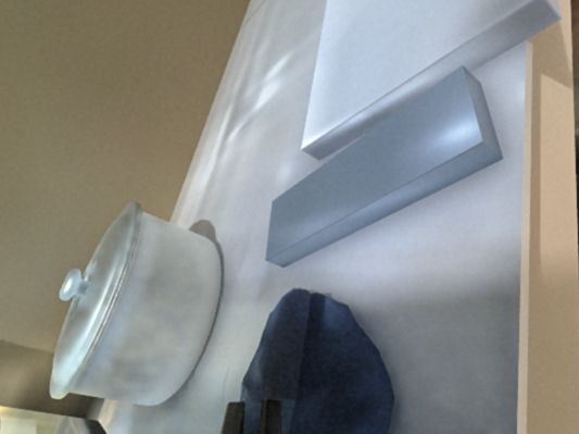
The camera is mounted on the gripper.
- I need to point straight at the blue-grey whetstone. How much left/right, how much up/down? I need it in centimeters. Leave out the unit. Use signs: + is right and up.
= +7, +10
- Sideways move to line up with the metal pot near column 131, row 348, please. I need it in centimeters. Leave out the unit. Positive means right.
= -10
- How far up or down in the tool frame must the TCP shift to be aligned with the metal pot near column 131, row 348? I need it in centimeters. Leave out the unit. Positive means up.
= -2
